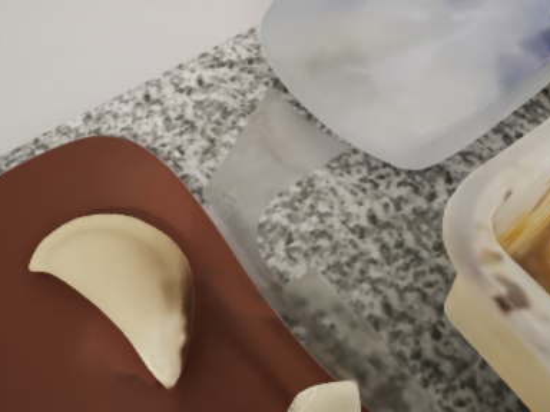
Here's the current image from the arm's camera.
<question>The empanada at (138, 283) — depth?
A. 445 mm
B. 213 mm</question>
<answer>B. 213 mm</answer>
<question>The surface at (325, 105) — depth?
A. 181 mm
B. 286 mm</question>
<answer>B. 286 mm</answer>
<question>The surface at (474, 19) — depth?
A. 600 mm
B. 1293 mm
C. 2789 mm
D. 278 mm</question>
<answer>D. 278 mm</answer>
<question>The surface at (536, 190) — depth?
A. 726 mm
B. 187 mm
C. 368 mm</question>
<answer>B. 187 mm</answer>
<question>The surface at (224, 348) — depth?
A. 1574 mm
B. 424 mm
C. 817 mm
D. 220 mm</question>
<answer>D. 220 mm</answer>
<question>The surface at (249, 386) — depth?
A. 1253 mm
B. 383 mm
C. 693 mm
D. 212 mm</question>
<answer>D. 212 mm</answer>
